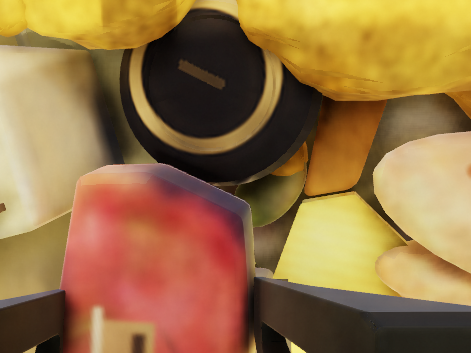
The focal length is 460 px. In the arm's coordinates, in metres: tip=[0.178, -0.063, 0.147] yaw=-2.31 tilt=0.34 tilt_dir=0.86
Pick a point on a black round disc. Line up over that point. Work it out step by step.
Black round disc: pixel (193, 105)
Spot straight below the gripper: (212, 243)
Error right in the picture ≈ 0.000 m
Error up in the picture ≈ 0.054 m
Picture right, in the arm's axes = (cos(yaw), sin(yaw)) = (cos(-2.31), sin(-2.31)) = (-0.674, -0.739)
Picture up, in the arm's axes = (-sin(yaw), cos(yaw)) = (0.739, -0.674)
Move = error right × picture right + error up × picture up = 0.000 × (-0.674, -0.739) + 0.054 × (0.739, -0.674) = (0.040, -0.036) m
New position = tip + move = (0.178, -0.063) + (0.040, -0.036) = (0.218, -0.099) m
Distance to move = √(0.040² + (-0.036)²) = 0.054 m
Lined up to begin with (within 0.02 m)? 0.054 ≥ 0.02, so no
